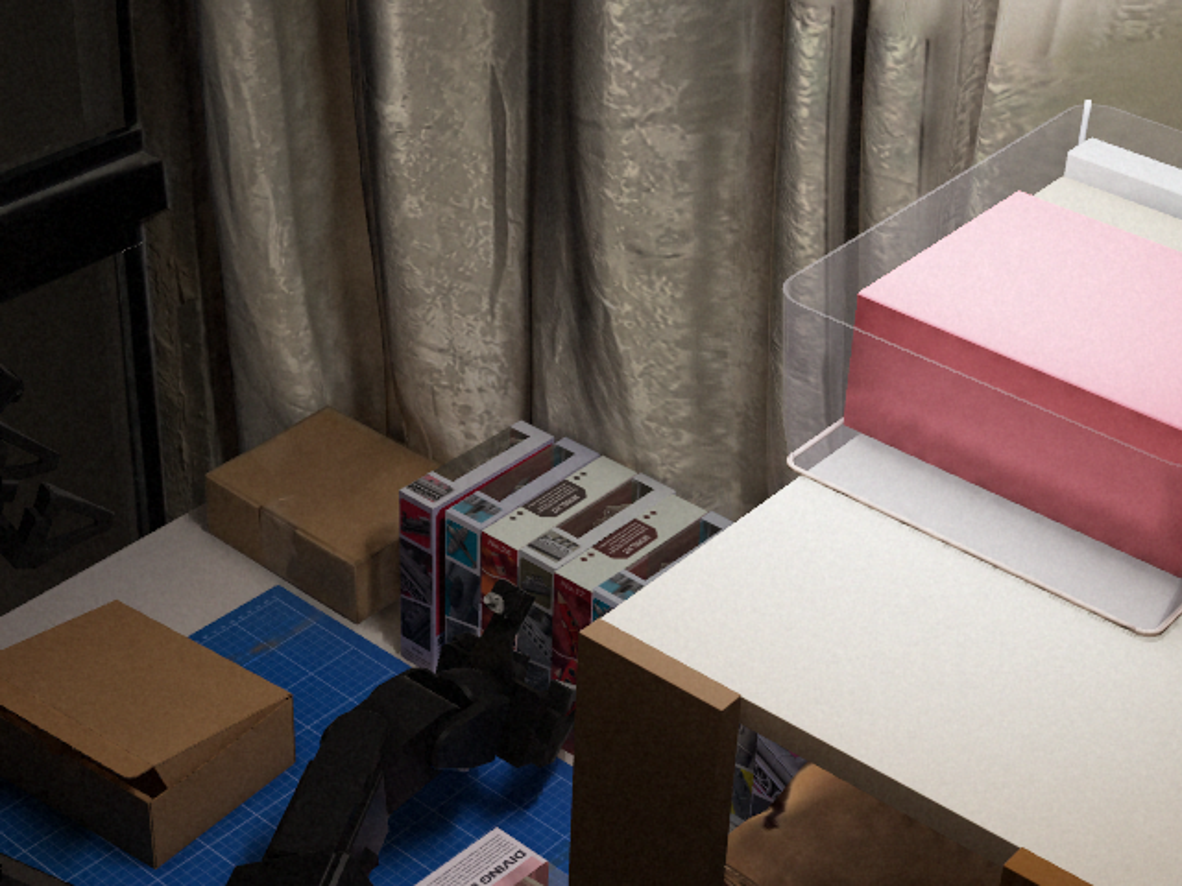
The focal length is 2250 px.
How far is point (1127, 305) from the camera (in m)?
1.165
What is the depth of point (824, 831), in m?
1.332
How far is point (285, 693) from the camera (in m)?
1.818
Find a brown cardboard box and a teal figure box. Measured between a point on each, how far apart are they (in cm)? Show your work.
Brown cardboard box: pixel (143, 781), depth ≈ 182.5 cm
Teal figure box: pixel (542, 477), depth ≈ 191.7 cm
Offset across the image ≈ 40.2 cm
Depth offset = 191.7 − 182.5 = 9.2 cm
Total distance = √(offset across the image² + depth offset²) = √(40.2² + 9.2²) = 41.2 cm
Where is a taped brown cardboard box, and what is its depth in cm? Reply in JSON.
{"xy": [314, 495], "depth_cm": 205.9}
